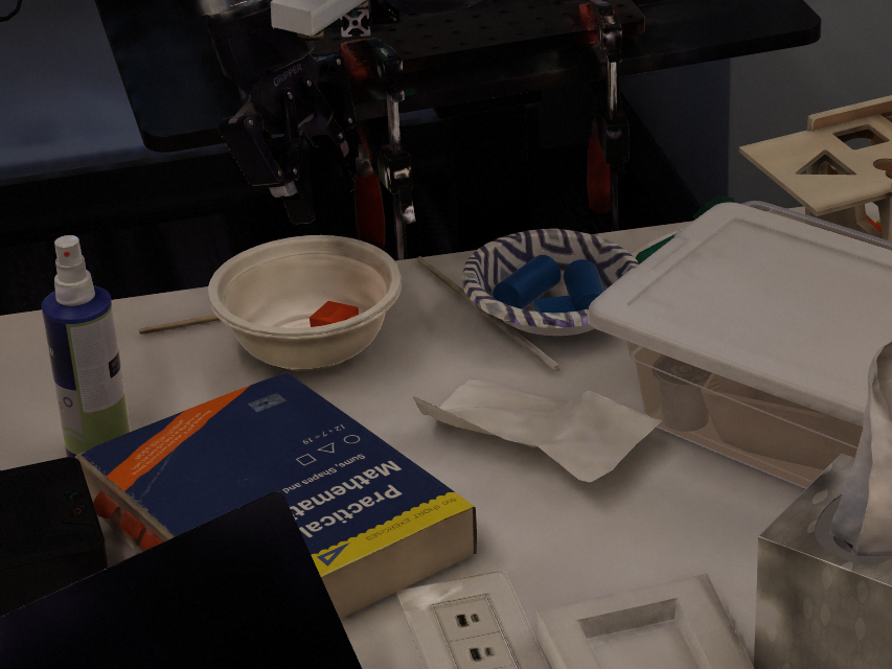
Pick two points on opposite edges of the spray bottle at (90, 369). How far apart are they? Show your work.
Physical size ≈ 5.1 cm
Opposite edges: (52, 376), (121, 364)
Size in pixels = √((121 - 52)² + (376 - 364)²) = 70 px
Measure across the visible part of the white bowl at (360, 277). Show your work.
Physical size ≈ 14.6 cm
Opposite edges: (210, 303), (394, 303)
Size in pixels = 394 - 210 = 184 px
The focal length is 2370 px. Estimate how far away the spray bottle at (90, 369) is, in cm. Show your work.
Depth = focal length × physical size / size in pixels = 2370 × 5.1 / 70 = 172.7 cm
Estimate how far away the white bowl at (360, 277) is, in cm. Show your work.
Depth = focal length × physical size / size in pixels = 2370 × 14.6 / 184 = 188.1 cm
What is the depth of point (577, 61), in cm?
203.8
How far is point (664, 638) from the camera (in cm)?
158.1
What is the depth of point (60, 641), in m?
1.354
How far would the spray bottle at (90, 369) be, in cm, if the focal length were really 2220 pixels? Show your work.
Depth = focal length × physical size / size in pixels = 2220 × 5.1 / 70 = 161.7 cm
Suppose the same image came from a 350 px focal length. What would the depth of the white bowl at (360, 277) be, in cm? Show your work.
Depth = focal length × physical size / size in pixels = 350 × 14.6 / 184 = 27.8 cm
